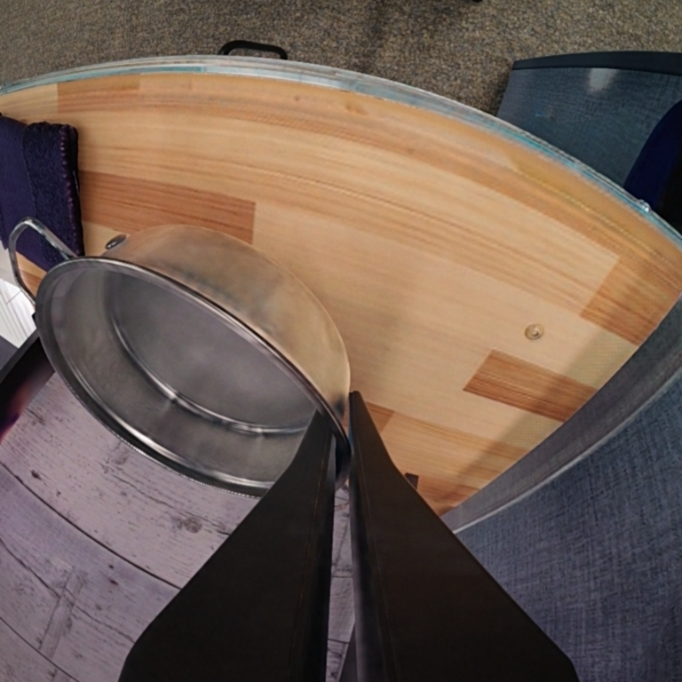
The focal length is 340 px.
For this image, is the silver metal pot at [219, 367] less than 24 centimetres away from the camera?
yes

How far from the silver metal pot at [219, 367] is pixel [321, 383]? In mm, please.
52 millimetres

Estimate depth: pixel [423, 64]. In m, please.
0.417 metres

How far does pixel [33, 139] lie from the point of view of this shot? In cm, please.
9.3 centimetres

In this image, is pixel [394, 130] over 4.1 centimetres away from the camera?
yes

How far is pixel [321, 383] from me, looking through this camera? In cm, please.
6.8 centimetres

